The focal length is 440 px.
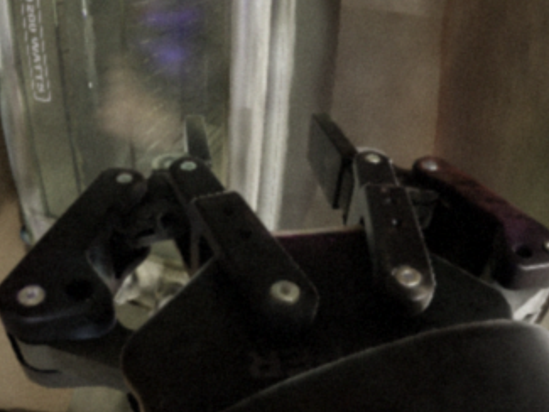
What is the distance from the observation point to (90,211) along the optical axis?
98mm

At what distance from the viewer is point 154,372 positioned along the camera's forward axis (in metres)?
0.068

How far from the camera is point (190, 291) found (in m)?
0.085

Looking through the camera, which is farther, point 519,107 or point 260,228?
point 519,107

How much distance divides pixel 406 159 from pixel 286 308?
0.612m

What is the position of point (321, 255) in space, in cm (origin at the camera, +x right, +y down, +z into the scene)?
(1.1, 1.1, 9.8)

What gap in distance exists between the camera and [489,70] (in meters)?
0.352

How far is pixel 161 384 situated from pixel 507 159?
0.932 feet

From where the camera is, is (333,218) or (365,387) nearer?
(365,387)

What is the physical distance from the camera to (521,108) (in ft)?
0.846

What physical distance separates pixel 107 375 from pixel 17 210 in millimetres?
409

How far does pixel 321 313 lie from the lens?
84 mm

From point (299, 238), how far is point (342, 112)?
0.606 metres

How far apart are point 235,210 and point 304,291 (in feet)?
0.091

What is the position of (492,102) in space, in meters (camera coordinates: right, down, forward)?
(0.188, -0.078, 0.333)

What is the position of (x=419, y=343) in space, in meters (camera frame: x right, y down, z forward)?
(0.017, 0.016, 0.047)

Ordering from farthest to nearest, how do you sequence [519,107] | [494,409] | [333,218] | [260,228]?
[333,218]
[519,107]
[260,228]
[494,409]

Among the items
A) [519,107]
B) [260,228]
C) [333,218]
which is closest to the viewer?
[260,228]

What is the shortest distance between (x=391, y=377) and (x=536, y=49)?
0.876 feet

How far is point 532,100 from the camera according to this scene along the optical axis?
0.236 meters

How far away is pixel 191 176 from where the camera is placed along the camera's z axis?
0.116 metres

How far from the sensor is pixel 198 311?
0.081m
